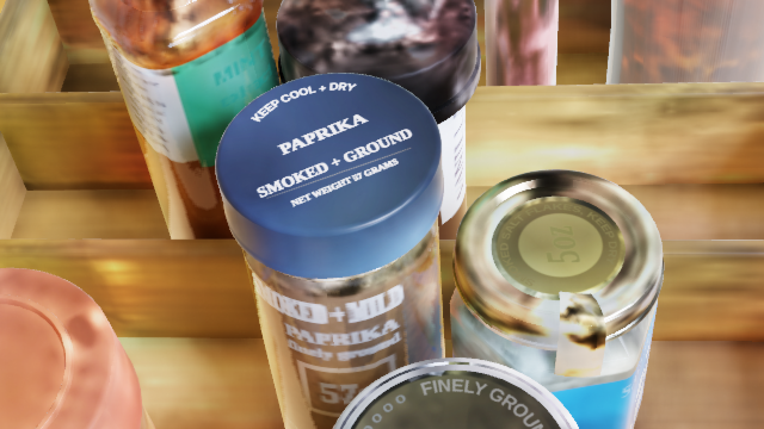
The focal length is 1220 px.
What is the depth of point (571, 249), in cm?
28.3
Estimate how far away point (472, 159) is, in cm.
38.9
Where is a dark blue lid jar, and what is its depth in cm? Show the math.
Location: (318, 181)
Edges: (247, 272), (438, 219)
Size in pixels = sqrt((438 - 247)^2 + (272 - 219)^2) = 198 px
Physical size ≈ 4.6 cm
Distance from the camera = focal length * physical size / size in pixels = 1220 * 4.6 / 198 = 28.3 cm
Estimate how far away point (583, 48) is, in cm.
43.5
